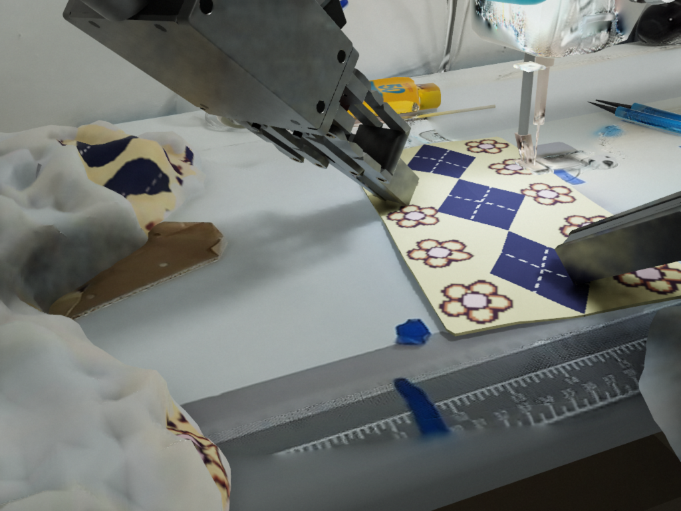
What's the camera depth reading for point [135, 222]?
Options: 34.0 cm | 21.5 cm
34.0 cm
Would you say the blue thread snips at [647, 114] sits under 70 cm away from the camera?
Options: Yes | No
Yes
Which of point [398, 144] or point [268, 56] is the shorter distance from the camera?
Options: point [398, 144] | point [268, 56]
point [268, 56]
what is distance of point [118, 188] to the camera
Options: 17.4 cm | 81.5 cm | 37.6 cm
37.6 cm
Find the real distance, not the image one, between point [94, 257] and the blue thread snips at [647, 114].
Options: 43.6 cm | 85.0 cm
43.6 cm
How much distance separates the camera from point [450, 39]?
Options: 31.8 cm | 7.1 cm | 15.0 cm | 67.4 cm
67.4 cm
